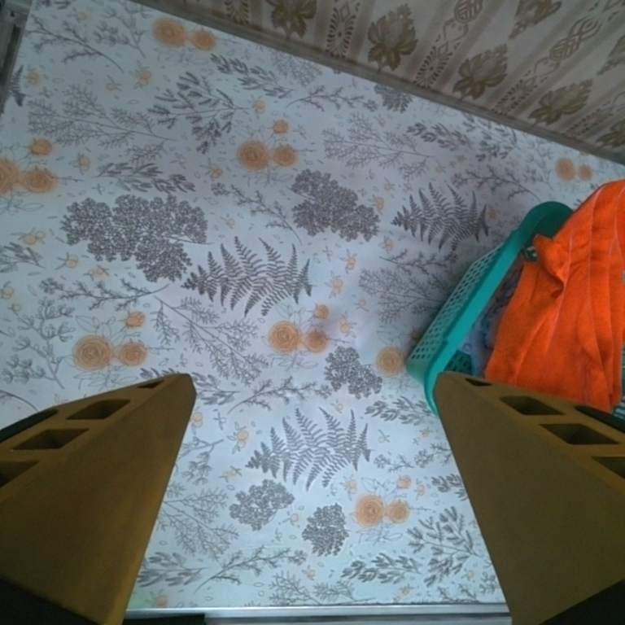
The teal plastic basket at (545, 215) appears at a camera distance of 25 cm.
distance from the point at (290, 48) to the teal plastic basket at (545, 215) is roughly 41 cm
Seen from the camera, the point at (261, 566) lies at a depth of 29 cm.
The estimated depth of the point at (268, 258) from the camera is 30 cm.
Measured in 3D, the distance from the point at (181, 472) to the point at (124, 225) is 30 cm.
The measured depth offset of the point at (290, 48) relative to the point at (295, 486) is 6 cm.
